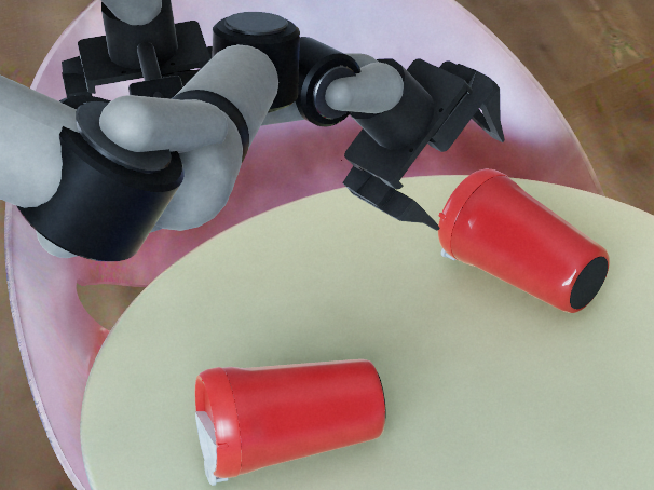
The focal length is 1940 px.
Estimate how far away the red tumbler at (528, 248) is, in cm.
168.4
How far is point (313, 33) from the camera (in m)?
2.060
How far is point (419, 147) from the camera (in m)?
1.525
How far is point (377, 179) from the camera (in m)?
1.562
